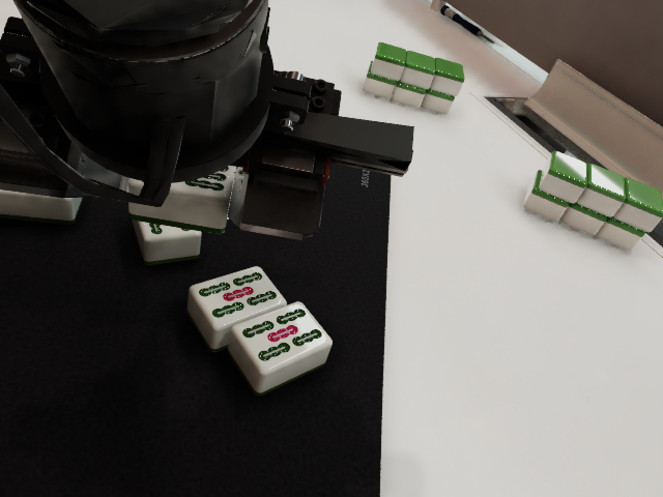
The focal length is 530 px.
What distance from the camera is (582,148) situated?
2.065ft

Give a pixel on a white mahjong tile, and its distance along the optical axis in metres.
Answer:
(270, 337), 0.267 metres

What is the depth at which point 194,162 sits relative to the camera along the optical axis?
0.15m

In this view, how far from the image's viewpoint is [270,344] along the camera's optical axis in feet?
0.86

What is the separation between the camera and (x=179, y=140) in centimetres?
13.5

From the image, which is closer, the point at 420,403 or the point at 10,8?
the point at 420,403

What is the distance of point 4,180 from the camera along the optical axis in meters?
0.17

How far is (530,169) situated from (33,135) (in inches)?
19.87

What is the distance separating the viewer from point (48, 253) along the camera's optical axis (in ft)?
0.99

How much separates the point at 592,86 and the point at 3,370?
654 millimetres

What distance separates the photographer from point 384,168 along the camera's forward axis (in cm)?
19.3

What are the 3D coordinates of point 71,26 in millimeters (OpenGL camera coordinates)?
(-49, 42, -98)

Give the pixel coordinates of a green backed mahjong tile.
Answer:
(564,173)

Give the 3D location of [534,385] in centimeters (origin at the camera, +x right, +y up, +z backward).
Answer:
(12.3, -8.4, -32.0)

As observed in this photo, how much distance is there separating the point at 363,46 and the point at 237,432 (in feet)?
1.90

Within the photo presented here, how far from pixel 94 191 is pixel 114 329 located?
155 mm

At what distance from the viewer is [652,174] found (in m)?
0.57

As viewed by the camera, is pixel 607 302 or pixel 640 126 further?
pixel 640 126

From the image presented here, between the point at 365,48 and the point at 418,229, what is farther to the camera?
the point at 365,48
